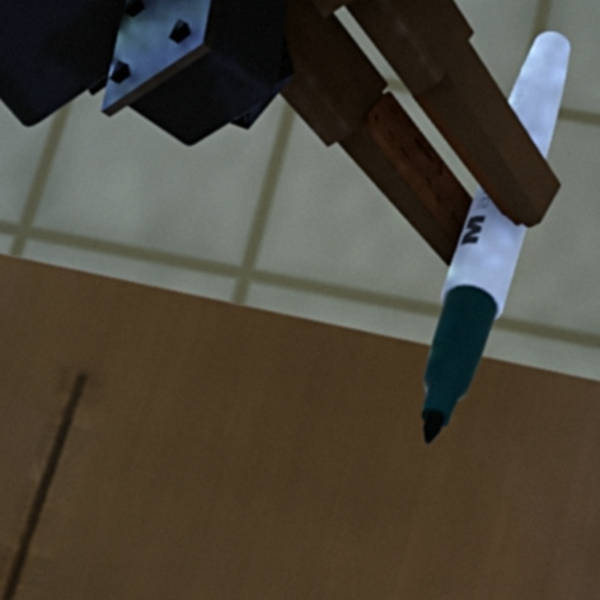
(1) What distance separates pixel (481,90) from the green marker at pixel (487,249) (centimeters)?
Solution: 3.1
(2) what is distance of pixel (456,380) to the camera
Use centimeters.
Solution: 33.3
(3) Measure pixel (456,380) to pixel (431,88), straight line. Use centimeters.
Solution: 5.8
(4) Find the real distance, not the image one, between pixel (48,62) and pixel (40,22). Use centimeters.
Solution: 0.9
(5) Please report the distance between the lens and the green marker at pixel (487,249). Use centimeters.
Solution: 35.4
(6) depth from camera for pixel (244,73)
Use centimeters.
Solution: 31.0
(7) How far is pixel (479,120) from pixel (244,73) (centimeters)?
Solution: 6.0
(8) what is distance of pixel (481,90) to the camera
Use centimeters.
Solution: 35.5
